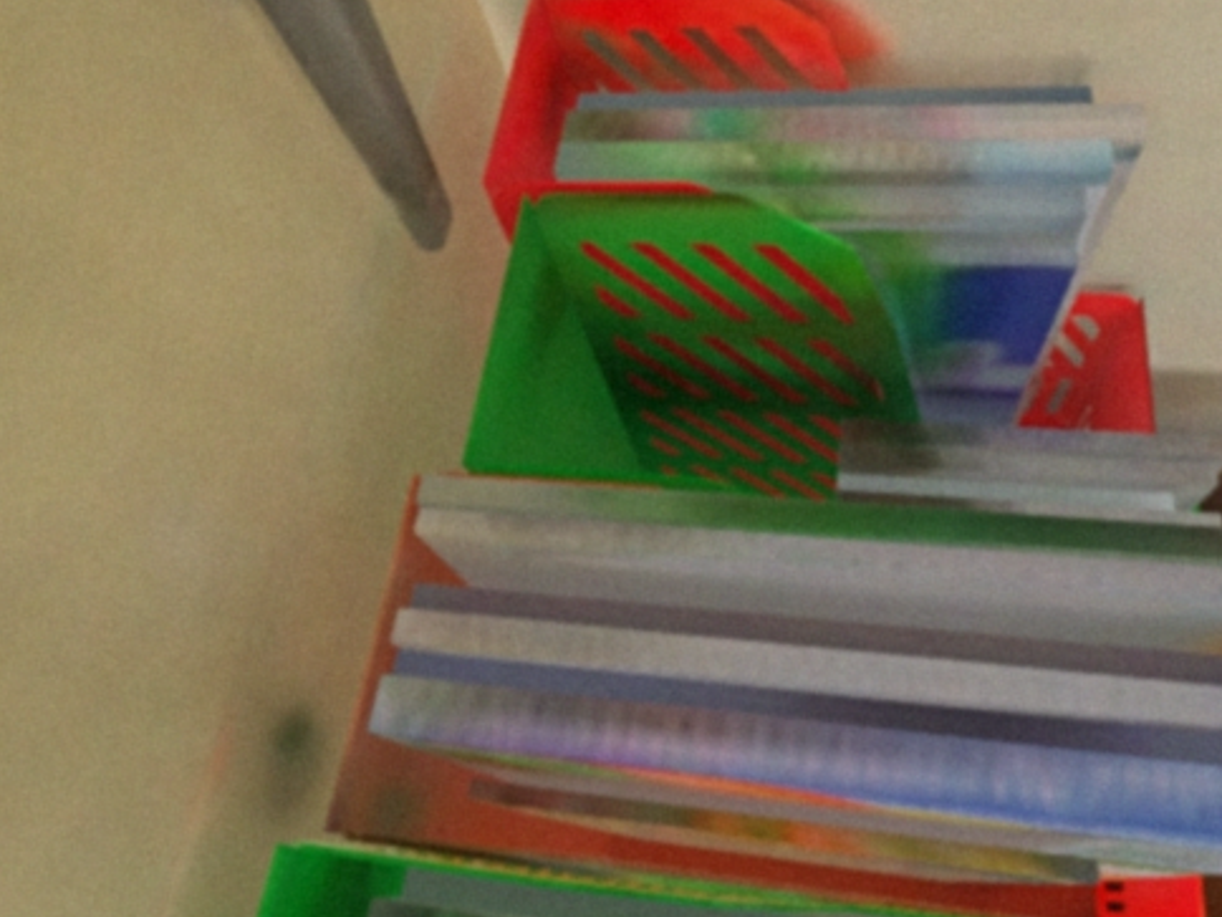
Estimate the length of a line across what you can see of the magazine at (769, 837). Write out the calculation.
Physical size ≈ 16.4 cm
Opposite edges: (470, 798), (1100, 880)
Size in the image = √((1100 − 470)² + (880 − 798)²) = 635 px
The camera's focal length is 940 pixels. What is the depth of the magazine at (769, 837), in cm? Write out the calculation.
Distance = focal length × physical size / size in the image = 940 × 16.4 / 635 = 24.3 cm
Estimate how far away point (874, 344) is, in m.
0.35
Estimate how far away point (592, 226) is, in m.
0.31
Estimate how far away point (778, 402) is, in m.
0.41
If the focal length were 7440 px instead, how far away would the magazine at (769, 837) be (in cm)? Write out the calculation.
Distance = focal length × physical size / size in the image = 7440 × 16.4 / 635 = 192.2 cm
